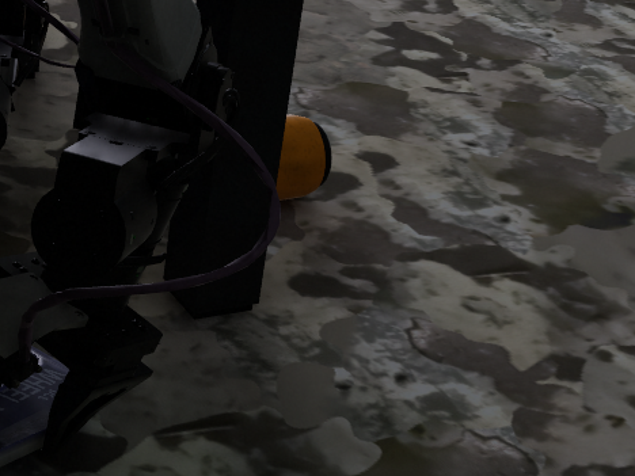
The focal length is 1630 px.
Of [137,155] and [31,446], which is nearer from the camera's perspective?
[137,155]

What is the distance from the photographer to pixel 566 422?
120.0 cm

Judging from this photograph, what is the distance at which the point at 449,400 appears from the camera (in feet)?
3.95

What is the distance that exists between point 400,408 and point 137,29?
0.40 m

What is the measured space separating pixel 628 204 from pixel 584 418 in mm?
402

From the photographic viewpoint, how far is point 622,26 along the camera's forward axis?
6.684ft

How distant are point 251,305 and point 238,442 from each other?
18.0 cm

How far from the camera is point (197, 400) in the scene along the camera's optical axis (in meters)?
1.16

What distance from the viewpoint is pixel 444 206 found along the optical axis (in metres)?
1.49

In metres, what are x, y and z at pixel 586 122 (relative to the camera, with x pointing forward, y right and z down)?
(1.730, 0.288, -0.123)

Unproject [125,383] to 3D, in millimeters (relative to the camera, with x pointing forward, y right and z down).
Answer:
(1044, -121, 92)

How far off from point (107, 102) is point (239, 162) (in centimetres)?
22.5

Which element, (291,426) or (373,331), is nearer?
(291,426)

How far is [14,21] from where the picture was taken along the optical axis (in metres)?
1.33

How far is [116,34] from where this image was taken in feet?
2.96

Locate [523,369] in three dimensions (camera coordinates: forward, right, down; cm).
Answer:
(125.7, 15.8, 10.1)

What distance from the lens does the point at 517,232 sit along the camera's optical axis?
1468 millimetres

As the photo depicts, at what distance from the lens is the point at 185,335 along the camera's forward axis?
123.0 centimetres

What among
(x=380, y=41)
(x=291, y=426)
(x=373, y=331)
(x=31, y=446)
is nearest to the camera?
(x=31, y=446)

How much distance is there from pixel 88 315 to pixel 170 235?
249 mm

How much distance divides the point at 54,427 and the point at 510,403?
13.80 inches

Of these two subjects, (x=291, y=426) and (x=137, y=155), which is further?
(x=291, y=426)

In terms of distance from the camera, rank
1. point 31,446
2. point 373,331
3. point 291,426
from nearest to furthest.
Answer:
point 31,446, point 291,426, point 373,331
